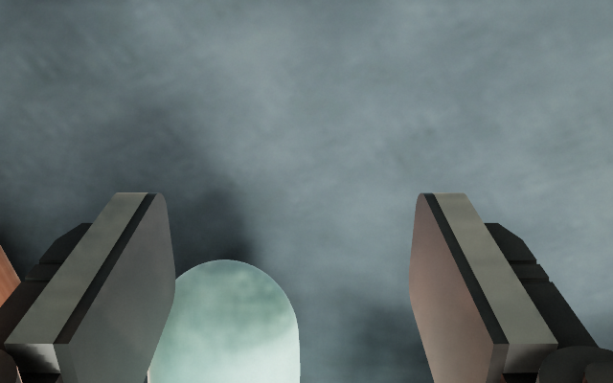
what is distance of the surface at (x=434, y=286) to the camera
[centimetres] Estimated at 7.7 cm.
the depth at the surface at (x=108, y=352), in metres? Maybe 0.065 m.
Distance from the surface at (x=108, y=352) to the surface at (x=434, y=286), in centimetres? Somewhere around 4.5 cm.
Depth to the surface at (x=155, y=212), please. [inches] It's roughly 3.3 in from the lens.
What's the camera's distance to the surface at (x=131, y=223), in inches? Looks like 3.0 in.
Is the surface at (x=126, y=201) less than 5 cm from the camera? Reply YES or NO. NO
